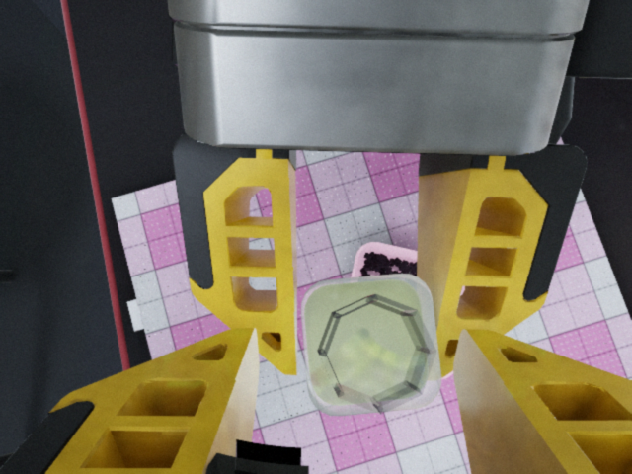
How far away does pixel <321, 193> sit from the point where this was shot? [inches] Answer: About 9.7 inches.
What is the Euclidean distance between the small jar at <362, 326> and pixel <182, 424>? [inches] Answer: Roughly 2.2 inches in a straight line.
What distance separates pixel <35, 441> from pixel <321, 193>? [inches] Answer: Around 7.3 inches, point to point.
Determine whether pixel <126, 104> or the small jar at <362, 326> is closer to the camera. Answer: Looks like the small jar at <362, 326>.
